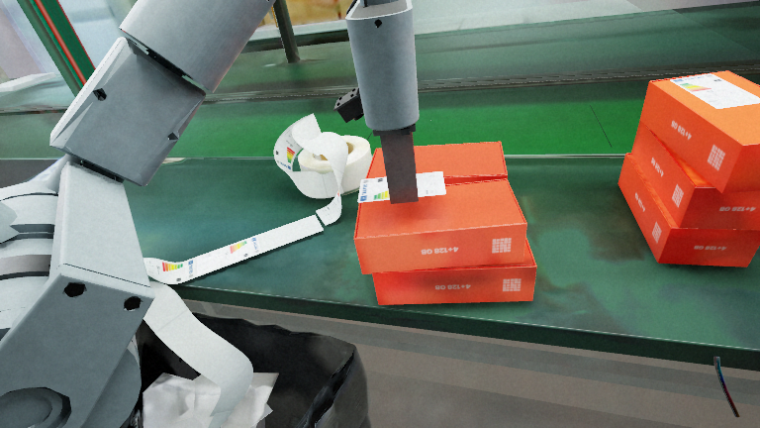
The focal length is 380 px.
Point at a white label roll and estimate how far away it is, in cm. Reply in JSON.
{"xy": [340, 168], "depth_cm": 63.5}
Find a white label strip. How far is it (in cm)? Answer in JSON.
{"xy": [213, 360], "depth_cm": 54.3}
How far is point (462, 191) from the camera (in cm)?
45.2
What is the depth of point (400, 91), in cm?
28.6
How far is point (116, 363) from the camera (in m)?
0.13
